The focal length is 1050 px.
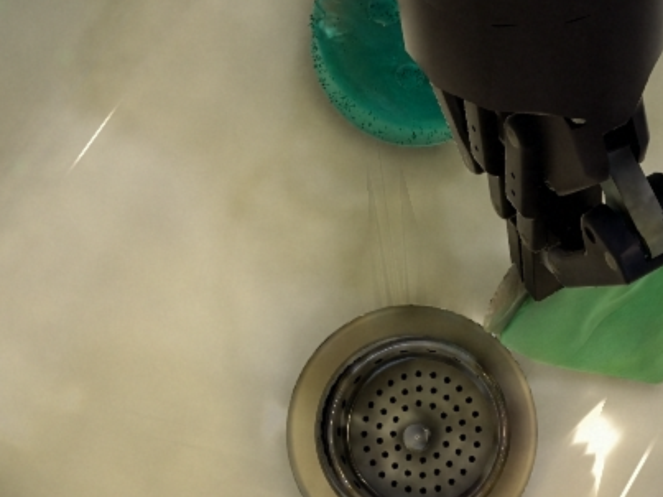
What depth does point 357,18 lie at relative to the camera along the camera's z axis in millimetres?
465

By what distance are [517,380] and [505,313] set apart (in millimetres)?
99

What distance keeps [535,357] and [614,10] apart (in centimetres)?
20.0

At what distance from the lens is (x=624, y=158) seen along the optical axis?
28.4 cm

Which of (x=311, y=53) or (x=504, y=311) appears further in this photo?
(x=311, y=53)

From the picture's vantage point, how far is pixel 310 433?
47.9cm

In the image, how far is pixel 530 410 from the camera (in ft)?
1.58

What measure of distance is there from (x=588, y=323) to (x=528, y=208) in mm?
109

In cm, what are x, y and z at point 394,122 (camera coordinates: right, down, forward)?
(2.8, -5.6, 46.4)

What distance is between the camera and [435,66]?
0.27 m

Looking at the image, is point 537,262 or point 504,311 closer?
point 537,262

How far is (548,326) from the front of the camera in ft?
1.32

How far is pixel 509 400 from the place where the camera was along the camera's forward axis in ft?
1.59

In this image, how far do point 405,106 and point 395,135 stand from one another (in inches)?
0.92

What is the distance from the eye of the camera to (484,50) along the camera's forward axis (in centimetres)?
25.4

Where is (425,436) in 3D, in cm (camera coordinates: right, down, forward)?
(4.3, 8.7, 48.5)

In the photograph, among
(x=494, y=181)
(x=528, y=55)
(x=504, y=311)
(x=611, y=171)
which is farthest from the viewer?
(x=504, y=311)
